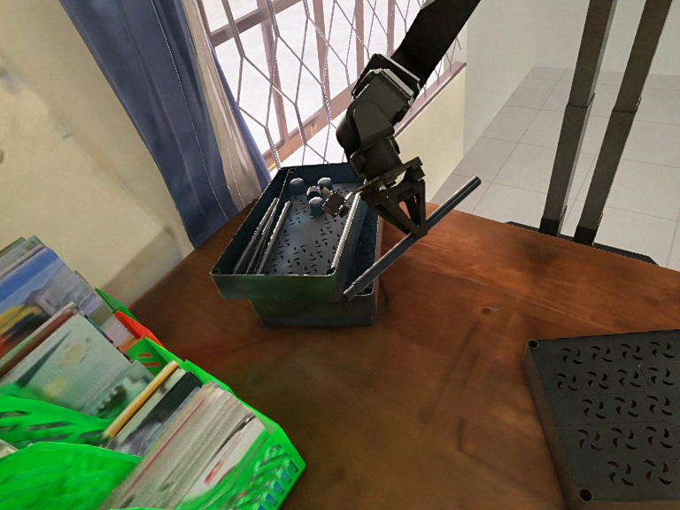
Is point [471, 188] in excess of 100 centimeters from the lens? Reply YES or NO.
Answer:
NO
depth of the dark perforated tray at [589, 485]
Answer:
49.7 centimeters
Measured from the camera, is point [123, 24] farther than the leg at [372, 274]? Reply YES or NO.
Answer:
YES
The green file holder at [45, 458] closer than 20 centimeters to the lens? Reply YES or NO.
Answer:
NO
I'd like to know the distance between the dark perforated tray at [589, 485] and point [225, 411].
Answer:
43.9 centimeters
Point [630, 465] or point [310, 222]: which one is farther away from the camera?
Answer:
Point [310, 222]
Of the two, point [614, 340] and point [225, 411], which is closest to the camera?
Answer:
Point [225, 411]
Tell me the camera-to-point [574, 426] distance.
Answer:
54.5 centimeters
